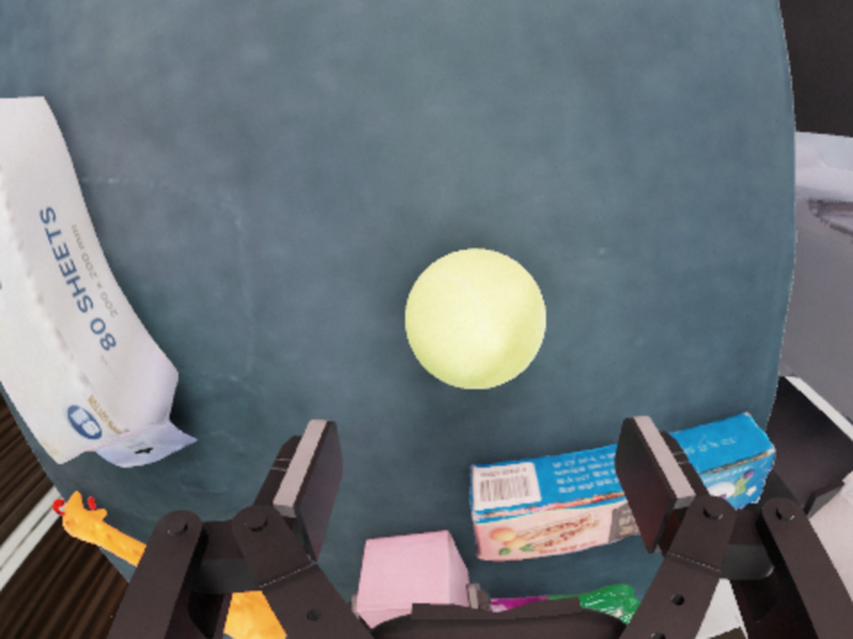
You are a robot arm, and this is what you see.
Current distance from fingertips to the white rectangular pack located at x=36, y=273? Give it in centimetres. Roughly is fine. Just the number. 25
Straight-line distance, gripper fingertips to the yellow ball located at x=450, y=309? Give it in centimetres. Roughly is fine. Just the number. 6
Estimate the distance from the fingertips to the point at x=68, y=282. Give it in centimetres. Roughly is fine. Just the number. 25
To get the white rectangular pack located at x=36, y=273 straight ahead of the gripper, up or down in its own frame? up
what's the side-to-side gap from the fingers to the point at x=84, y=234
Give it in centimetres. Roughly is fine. 25 left
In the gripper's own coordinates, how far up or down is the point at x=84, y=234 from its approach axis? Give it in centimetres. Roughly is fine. 4 up
